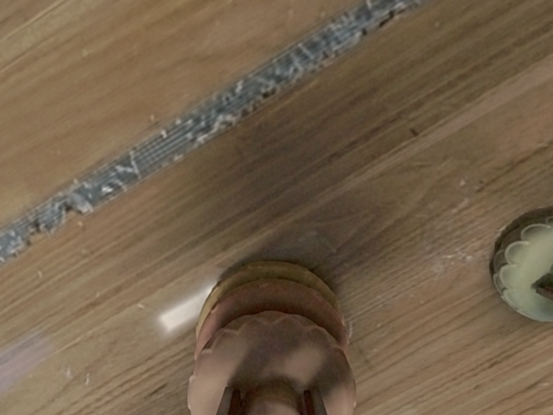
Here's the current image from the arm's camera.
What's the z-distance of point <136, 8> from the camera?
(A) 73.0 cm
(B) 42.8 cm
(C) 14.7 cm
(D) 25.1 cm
C
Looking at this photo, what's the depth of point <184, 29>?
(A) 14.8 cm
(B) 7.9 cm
A
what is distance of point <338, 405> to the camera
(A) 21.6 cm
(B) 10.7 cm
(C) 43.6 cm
B
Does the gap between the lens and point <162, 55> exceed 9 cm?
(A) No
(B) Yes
B
